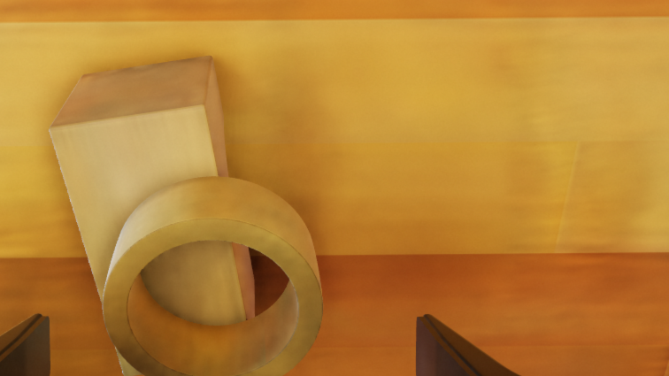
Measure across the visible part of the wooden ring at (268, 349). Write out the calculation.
True size ≈ 3.8 cm
Edges: (104, 285), (321, 285)
Size in the image = 321 − 104 = 217 px
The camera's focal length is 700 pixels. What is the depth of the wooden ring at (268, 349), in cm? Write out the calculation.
Distance from the camera = focal length × true size / size in the image = 700 × 3.8 / 217 = 12.3 cm
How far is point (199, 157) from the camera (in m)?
0.13
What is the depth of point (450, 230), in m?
0.17
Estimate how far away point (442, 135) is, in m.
0.16
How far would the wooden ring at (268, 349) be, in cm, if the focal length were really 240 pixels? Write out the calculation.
Distance from the camera = focal length × true size / size in the image = 240 × 3.8 / 217 = 4.2 cm
